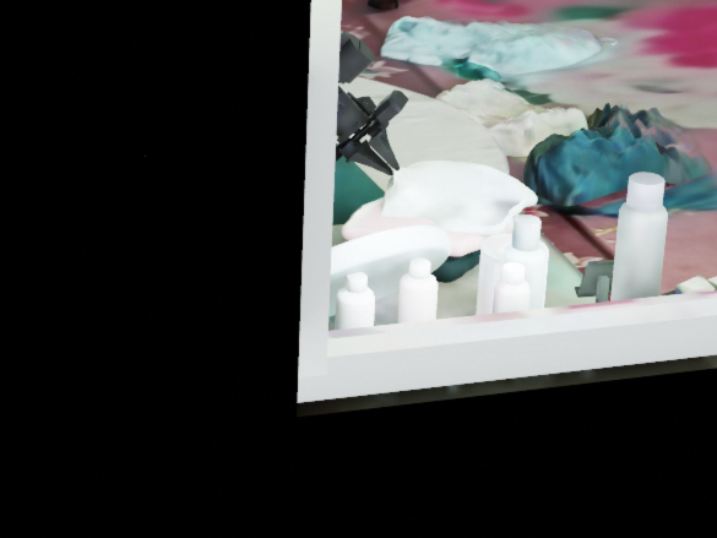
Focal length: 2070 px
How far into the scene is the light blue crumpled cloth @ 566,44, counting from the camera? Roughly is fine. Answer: 4.5 m
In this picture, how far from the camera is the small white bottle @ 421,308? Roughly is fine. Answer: 2.9 m
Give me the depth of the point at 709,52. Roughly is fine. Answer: 4.6 m
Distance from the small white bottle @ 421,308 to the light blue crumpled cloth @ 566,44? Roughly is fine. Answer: 1.7 m
